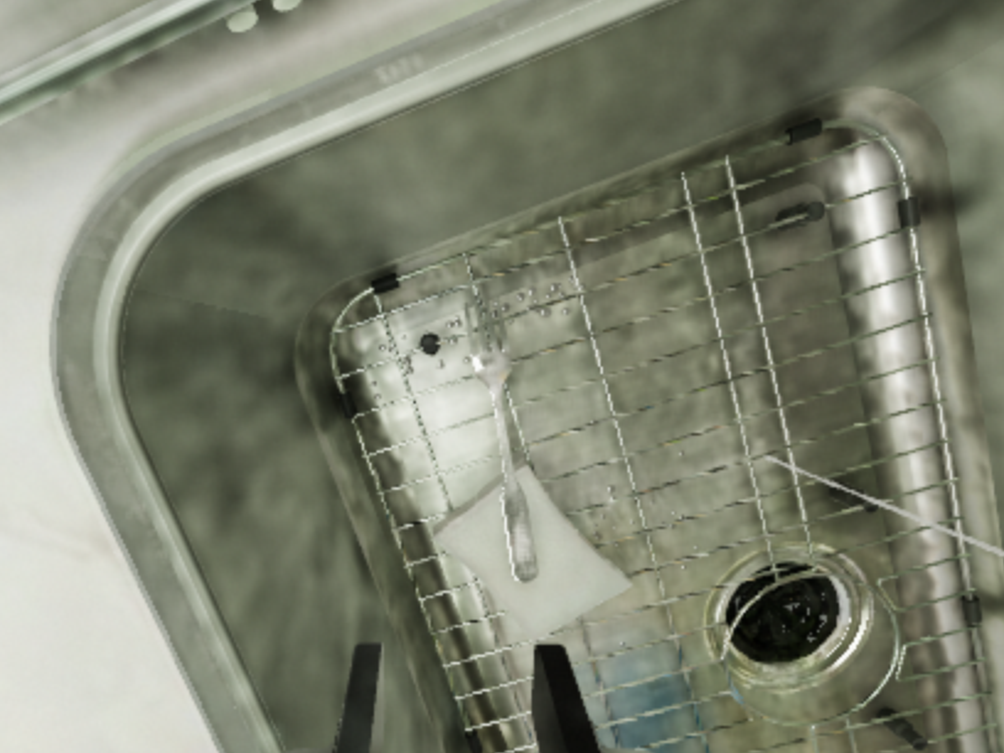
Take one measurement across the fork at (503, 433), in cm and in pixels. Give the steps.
Real span ≈ 14.3 cm
Endpoints: (490, 352), (528, 582)
Span in the image = sqrt((528 - 490)^2 + (582 - 352)^2) = 233 px
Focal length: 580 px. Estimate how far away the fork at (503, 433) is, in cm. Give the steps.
Distance = focal length * real span / span in the image = 580 * 14.3 / 233 = 35.6 cm
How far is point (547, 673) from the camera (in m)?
0.118
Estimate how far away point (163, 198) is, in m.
0.163
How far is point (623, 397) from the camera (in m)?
0.397
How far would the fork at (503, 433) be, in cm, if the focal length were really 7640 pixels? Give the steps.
Distance = focal length * real span / span in the image = 7640 * 14.3 / 233 = 468.9 cm
